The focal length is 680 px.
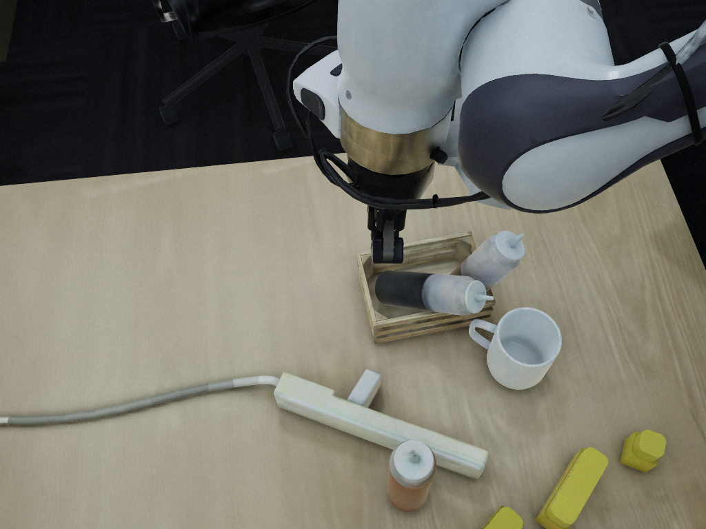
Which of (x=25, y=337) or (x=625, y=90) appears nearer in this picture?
(x=625, y=90)

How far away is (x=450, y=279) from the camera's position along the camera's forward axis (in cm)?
82.7

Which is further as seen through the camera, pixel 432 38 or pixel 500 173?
pixel 432 38

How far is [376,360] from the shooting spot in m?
0.899

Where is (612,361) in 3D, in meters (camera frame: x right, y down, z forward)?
(0.338, 0.126, 0.892)

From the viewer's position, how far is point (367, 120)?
48.9cm

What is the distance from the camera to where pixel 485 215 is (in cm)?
100.7

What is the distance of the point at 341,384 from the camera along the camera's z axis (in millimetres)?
884

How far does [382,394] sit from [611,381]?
11.55 inches

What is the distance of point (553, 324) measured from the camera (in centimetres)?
82.1

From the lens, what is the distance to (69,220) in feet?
3.341

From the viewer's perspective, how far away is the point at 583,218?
100.1cm

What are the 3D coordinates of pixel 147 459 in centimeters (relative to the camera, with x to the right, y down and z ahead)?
(-25.3, 23.9, 84.2)

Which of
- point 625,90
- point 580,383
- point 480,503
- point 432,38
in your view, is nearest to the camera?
point 625,90

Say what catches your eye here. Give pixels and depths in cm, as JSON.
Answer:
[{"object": "yellow toy brick", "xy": [581, 474], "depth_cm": 76.4}, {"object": "chair", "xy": [192, 22], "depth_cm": 161.5}, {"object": "white power strip", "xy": [360, 421], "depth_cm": 80.8}, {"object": "white mug", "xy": [521, 363], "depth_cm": 79.7}, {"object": "bottle", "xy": [422, 291], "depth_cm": 84.7}]

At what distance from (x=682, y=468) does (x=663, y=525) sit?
2.95 inches

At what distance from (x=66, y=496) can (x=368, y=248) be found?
0.501 m

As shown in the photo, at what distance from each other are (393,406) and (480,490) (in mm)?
145
